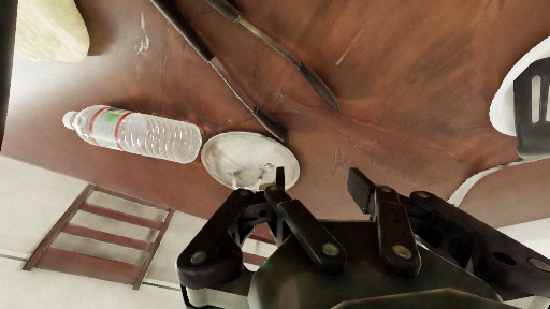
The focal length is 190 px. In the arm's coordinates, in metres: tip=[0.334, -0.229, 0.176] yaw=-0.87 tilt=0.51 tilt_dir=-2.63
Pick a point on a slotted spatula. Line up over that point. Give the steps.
Slotted spatula: at (530, 144)
Where the gripper would land: (313, 100)
Error right in the image ~ 0.232 m
Error up in the image ~ -0.006 m
Image right, in the arm's axes = (cos(yaw), sin(yaw)) = (cos(-0.87), sin(-0.87)) = (0.645, -0.764)
Image up, in the arm's axes = (-sin(yaw), cos(yaw)) = (0.764, 0.645)
Move = error right * image right + error up * image up = 0.232 * (0.645, -0.764) + (-0.006) * (0.764, 0.645) = (0.145, -0.181) m
Goal = tip + move = (0.334, -0.229) + (0.145, -0.181) = (0.479, -0.410) m
Distance to move = sqrt(0.145**2 + (-0.181)**2) = 0.232 m
Lined up to begin with (within 0.02 m)? 0.232 >= 0.02, so no
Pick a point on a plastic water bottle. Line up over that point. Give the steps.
Plastic water bottle: at (130, 134)
Where the gripper would land: (313, 100)
Error right in the image ~ -0.250 m
Error up in the image ~ -0.039 m
Image right, in the arm's axes = (cos(yaw), sin(yaw)) = (cos(-0.87), sin(-0.87)) = (0.645, -0.764)
Image up, in the arm's axes = (-sin(yaw), cos(yaw)) = (0.764, 0.645)
Move = error right * image right + error up * image up = -0.250 * (0.645, -0.764) + (-0.039) * (0.764, 0.645) = (-0.191, 0.166) m
Goal = tip + move = (0.334, -0.229) + (-0.191, 0.166) = (0.143, -0.063) m
Distance to move = sqrt((-0.191)**2 + 0.166**2) = 0.253 m
Lined up to begin with (within 0.02 m)? 0.253 >= 0.02, so no
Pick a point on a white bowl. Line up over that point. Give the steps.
White bowl: at (498, 107)
Where the gripper would land: (313, 100)
Error right in the image ~ 0.190 m
Error up in the image ~ 0.023 m (as if seen from straight overhead; perspective puts the point's pixel below the landing spot)
Image right, in the arm's axes = (cos(yaw), sin(yaw)) = (cos(-0.87), sin(-0.87)) = (0.645, -0.764)
Image up, in the arm's axes = (-sin(yaw), cos(yaw)) = (0.764, 0.645)
Move = error right * image right + error up * image up = 0.190 * (0.645, -0.764) + 0.023 * (0.764, 0.645) = (0.140, -0.130) m
Goal = tip + move = (0.334, -0.229) + (0.140, -0.130) = (0.474, -0.359) m
Distance to move = sqrt(0.140**2 + (-0.130)**2) = 0.191 m
Lined up to begin with (within 0.02 m)? 0.191 >= 0.02, so no
